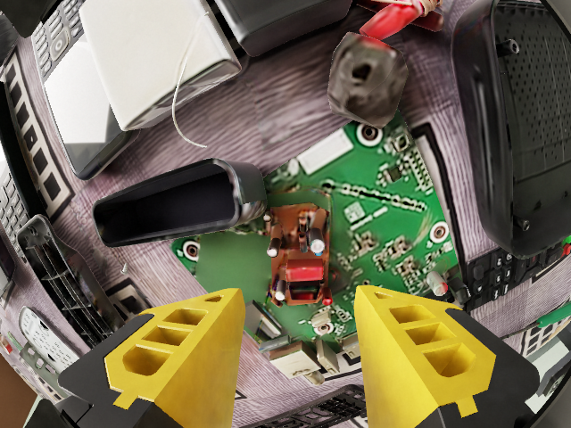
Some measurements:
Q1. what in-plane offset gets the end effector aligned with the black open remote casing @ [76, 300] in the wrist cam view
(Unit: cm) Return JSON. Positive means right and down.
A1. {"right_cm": -14.3, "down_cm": 3.5}

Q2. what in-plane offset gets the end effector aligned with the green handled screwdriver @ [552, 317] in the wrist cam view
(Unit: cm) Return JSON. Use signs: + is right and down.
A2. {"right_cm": 23.4, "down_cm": 6.8}

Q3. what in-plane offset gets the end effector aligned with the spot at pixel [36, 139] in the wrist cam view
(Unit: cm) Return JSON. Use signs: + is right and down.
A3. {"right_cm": -17.1, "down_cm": -6.6}

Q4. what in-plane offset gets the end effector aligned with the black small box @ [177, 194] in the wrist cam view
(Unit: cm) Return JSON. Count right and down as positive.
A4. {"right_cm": -5.6, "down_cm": -2.8}

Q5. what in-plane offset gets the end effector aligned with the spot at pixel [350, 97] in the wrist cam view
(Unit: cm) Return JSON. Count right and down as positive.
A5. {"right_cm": 1.6, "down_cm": -7.0}

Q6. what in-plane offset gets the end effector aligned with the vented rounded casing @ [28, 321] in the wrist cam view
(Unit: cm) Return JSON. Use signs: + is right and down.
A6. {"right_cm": -30.4, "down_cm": 11.7}

